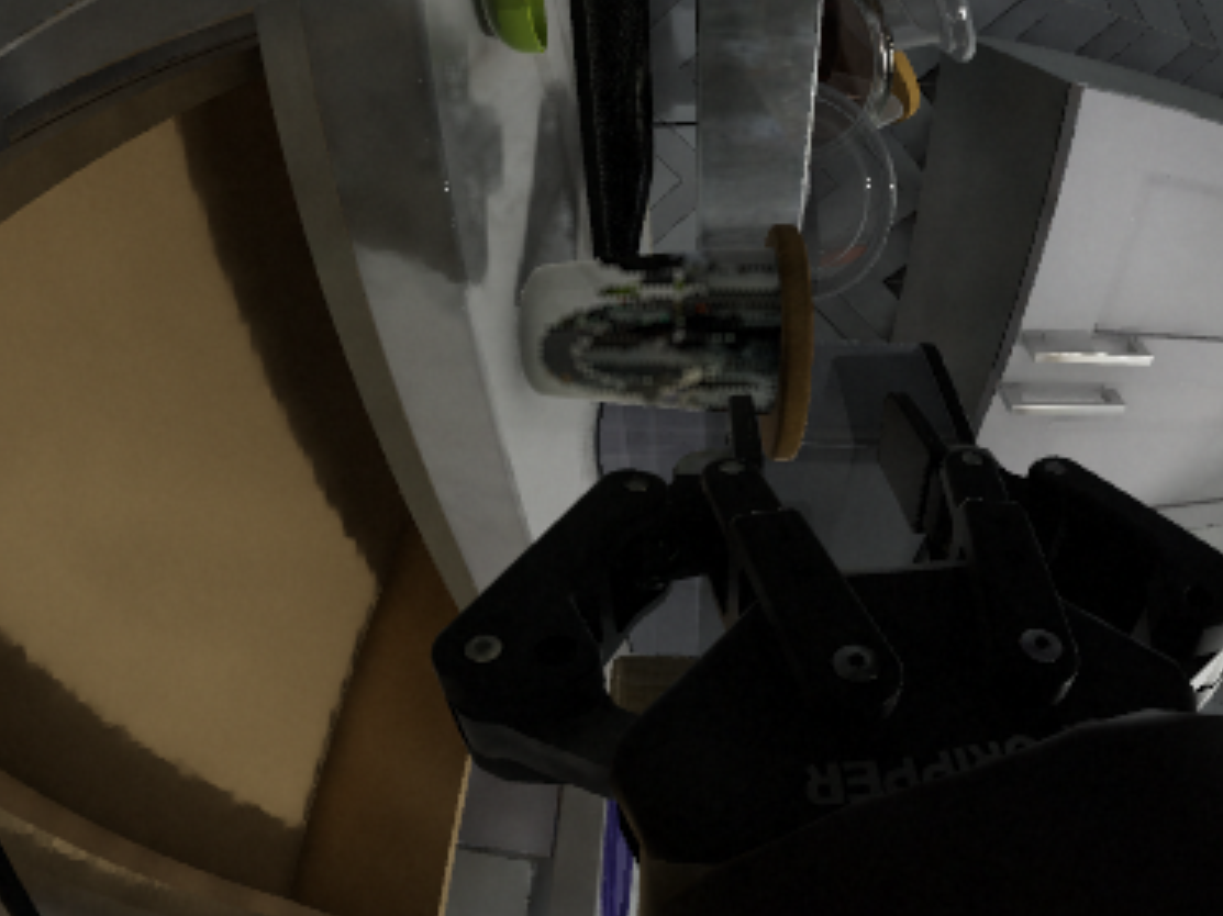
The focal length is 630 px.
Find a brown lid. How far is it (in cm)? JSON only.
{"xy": [799, 308], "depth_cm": 21.0}
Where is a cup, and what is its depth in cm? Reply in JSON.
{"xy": [588, 321], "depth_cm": 22.3}
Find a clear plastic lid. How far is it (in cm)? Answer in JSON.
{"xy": [848, 133], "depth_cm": 32.5}
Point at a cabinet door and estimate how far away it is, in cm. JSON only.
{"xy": [1221, 261], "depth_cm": 46.9}
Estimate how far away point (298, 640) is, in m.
0.363
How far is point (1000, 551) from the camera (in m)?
0.084
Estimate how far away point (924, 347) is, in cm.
46.0
